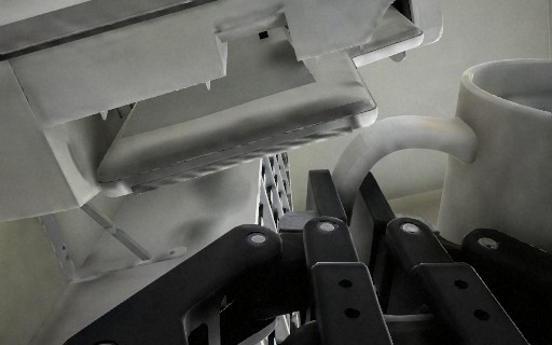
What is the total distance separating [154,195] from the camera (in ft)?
3.611

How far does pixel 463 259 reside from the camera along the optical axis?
0.418 feet

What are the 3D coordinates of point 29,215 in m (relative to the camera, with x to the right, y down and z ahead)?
(-0.188, 0.033, 0.377)

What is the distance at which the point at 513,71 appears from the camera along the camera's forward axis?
0.187 meters

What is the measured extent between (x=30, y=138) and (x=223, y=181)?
731mm

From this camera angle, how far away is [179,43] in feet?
1.072

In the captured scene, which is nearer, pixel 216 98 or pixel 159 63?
pixel 159 63

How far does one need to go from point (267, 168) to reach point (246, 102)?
2.994ft

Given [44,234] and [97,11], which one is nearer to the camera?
[97,11]

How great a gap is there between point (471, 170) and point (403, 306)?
0.179 feet

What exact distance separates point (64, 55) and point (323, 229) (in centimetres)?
27.0

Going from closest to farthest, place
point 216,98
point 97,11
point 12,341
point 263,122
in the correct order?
point 97,11 < point 263,122 < point 216,98 < point 12,341

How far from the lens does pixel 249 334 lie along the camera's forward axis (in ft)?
0.403

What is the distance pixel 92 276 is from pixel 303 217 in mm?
747

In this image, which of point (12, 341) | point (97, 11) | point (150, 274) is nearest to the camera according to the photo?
point (97, 11)

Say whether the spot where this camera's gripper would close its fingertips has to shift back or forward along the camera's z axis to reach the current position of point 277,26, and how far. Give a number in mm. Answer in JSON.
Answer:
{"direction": "forward", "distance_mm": 172}

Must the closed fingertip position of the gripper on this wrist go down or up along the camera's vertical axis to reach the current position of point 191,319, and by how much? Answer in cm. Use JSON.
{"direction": "down", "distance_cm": 2.2}

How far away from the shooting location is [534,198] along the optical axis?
0.133 m

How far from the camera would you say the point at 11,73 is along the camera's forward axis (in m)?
0.331

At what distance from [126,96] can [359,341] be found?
293 mm

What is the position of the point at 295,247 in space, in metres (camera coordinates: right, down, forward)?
(0.005, 0.019, 0.127)

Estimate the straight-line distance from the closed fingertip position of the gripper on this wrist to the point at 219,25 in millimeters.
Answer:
190

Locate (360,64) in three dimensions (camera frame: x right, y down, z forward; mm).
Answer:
(89, -114, 520)

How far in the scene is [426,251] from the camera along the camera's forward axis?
119mm

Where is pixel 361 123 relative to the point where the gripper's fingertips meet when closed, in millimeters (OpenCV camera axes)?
(47, -47, 218)

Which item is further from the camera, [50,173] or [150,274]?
[150,274]

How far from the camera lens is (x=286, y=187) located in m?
1.847
